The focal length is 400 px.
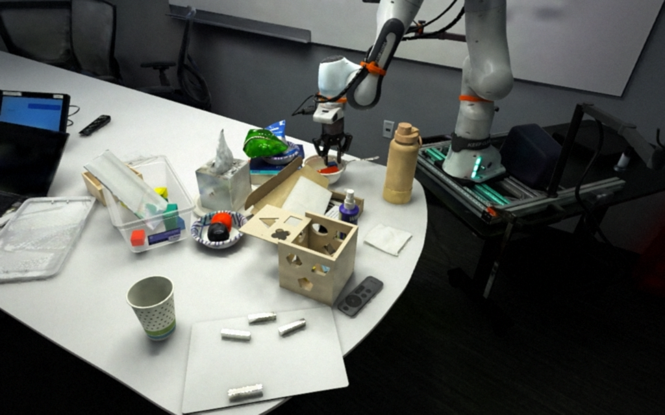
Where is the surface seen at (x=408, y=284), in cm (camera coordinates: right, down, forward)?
(40.1, 40.5, 208.6)

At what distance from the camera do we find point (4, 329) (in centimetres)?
173.5

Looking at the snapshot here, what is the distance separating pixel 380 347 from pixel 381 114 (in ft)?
4.96

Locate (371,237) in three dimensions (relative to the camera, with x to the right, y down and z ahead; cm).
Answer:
(11.0, 8.6, 113.0)

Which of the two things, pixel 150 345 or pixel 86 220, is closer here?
pixel 150 345

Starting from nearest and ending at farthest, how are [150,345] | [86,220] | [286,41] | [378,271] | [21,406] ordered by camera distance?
[150,345]
[378,271]
[86,220]
[21,406]
[286,41]

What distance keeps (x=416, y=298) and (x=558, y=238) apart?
85.9 centimetres

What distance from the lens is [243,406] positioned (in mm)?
719

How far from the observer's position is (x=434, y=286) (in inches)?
81.86

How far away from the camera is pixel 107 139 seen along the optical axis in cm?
159.4

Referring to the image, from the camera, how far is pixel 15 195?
4.054 feet

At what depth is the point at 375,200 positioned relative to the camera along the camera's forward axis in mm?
1314

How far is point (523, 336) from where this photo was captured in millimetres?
1842

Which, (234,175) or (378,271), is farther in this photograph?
(234,175)

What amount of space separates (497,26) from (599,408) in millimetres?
1502

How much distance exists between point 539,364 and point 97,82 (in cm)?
260.6

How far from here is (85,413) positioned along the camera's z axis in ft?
4.77
